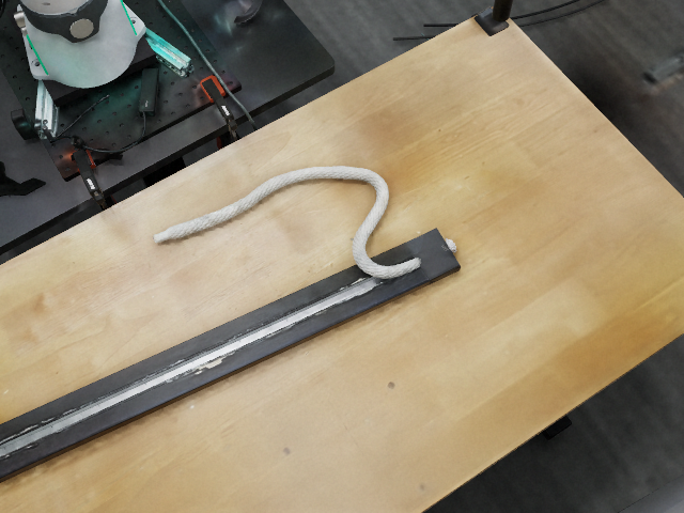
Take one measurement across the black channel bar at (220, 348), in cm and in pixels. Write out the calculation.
True size ≈ 6.9 cm
Opposite edges: (212, 329), (233, 375)
Size in pixels = sqrt((233 - 212)^2 + (375 - 329)^2) = 51 px
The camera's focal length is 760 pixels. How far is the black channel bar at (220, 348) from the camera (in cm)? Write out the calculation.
Distance = focal length * true size / size in pixels = 760 * 6.9 / 51 = 102.8 cm
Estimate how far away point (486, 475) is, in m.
1.654
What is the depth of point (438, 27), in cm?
219.2
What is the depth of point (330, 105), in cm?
118.6
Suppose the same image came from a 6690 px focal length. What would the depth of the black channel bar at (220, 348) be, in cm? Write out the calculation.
Distance = focal length * true size / size in pixels = 6690 * 6.9 / 51 = 905.1 cm
